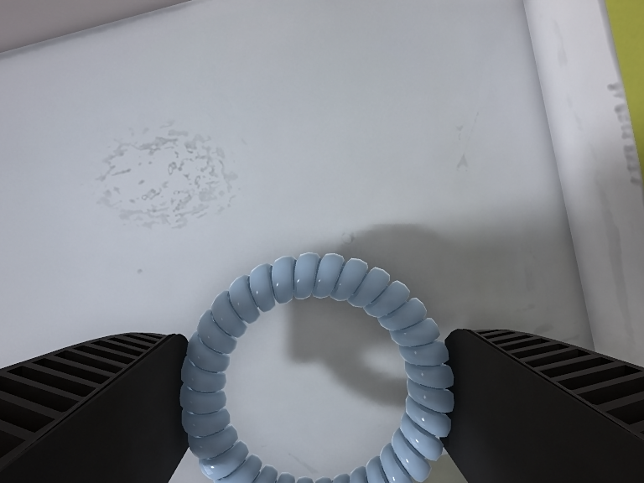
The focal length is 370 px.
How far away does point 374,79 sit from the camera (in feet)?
0.35

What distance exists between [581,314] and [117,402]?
0.400 ft

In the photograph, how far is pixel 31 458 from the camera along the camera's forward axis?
0.115ft

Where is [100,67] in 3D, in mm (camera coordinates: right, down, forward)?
(-63, -50, 103)

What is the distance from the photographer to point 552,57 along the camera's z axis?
102 millimetres

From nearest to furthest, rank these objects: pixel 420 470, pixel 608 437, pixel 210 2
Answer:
pixel 608 437, pixel 420 470, pixel 210 2

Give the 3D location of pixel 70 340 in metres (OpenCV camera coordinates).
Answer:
(-0.076, 0.030, 0.109)

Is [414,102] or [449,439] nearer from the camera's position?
[449,439]

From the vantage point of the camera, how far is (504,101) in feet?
0.35

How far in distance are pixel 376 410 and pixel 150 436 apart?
0.237 ft

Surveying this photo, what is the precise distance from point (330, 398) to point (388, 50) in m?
0.10

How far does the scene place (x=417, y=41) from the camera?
10.6 cm

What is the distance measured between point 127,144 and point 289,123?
4.7 centimetres

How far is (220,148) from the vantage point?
0.11 m

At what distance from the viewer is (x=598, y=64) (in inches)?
3.57

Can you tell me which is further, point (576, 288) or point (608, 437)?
point (576, 288)

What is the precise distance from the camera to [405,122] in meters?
0.11
